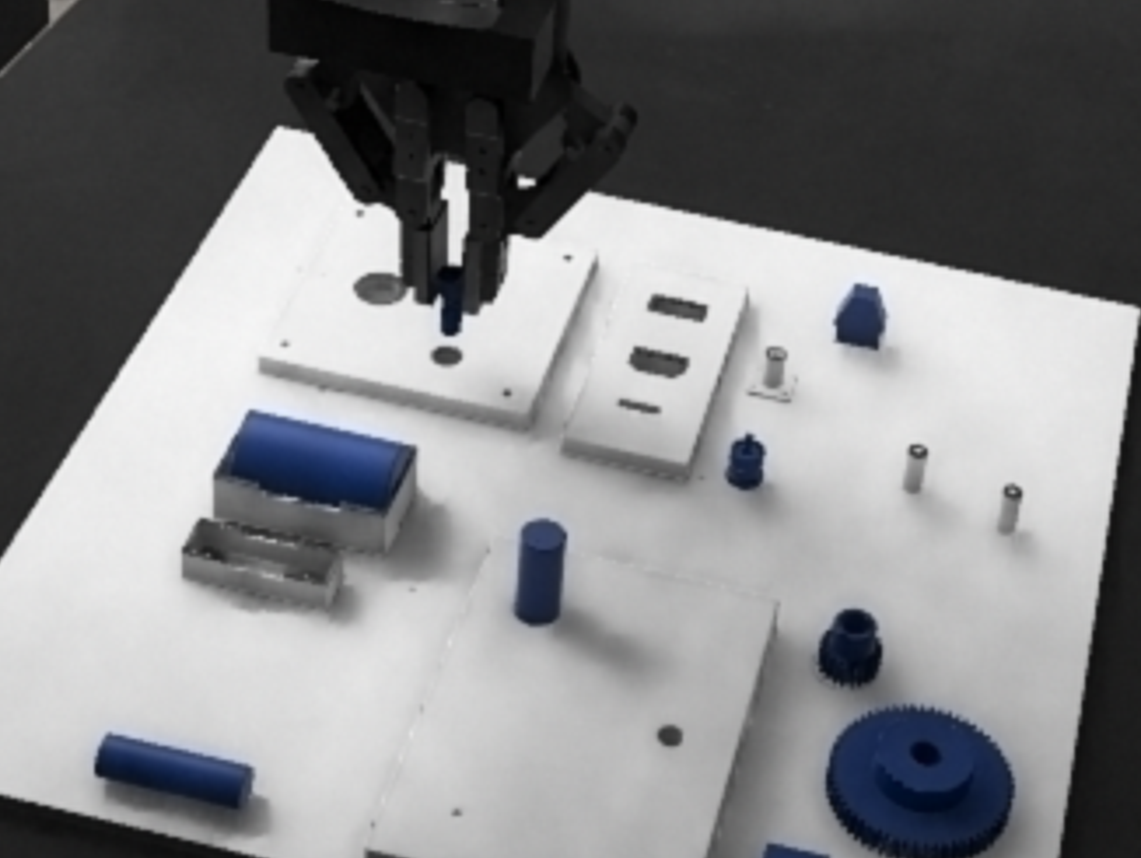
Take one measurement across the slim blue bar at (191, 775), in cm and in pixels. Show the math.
True size ≈ 5.1 cm
Edge pixels: (98, 753), (251, 789)
Size in the image = √((251 − 98)² + (789 − 753)²) = 157 px
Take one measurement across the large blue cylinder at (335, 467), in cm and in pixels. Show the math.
True size ≈ 6.0 cm
Edge pixels: (235, 445), (394, 481)
Size in the image = √((394 − 235)² + (481 − 445)²) = 163 px
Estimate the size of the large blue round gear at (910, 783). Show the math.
True size ≈ 6.2 cm
Edge pixels: (830, 763), (1010, 808)
Size in the image = √((1010 − 830)² + (808 − 763)²) = 186 px
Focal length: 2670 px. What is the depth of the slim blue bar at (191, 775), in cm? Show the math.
Distance = focal length × true size ÷ size in the image = 2670 × 5.1 ÷ 157 = 86.7 cm
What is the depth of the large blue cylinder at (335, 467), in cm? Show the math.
Distance = focal length × true size ÷ size in the image = 2670 × 6.0 ÷ 163 = 98.3 cm
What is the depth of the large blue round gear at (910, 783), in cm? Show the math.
Distance = focal length × true size ÷ size in the image = 2670 × 6.2 ÷ 186 = 89.0 cm
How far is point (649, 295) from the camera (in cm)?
108.9
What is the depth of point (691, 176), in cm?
118.4
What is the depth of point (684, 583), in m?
0.95
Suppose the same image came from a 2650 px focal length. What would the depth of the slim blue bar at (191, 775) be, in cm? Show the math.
Distance = focal length × true size ÷ size in the image = 2650 × 5.1 ÷ 157 = 86.1 cm
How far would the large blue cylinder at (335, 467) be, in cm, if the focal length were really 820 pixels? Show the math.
Distance = focal length × true size ÷ size in the image = 820 × 6.0 ÷ 163 = 30.2 cm
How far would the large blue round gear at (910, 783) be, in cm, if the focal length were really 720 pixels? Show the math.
Distance = focal length × true size ÷ size in the image = 720 × 6.2 ÷ 186 = 24.0 cm
